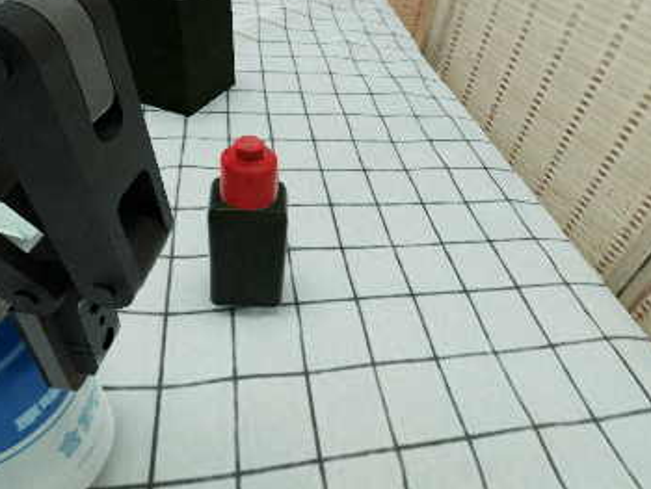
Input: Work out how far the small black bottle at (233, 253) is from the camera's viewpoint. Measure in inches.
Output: 9.7
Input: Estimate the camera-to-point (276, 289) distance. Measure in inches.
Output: 10.5
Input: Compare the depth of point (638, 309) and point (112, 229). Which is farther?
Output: point (638, 309)
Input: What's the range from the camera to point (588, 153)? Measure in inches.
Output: 22.3
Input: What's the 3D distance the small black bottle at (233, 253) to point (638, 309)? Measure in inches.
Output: 20.3
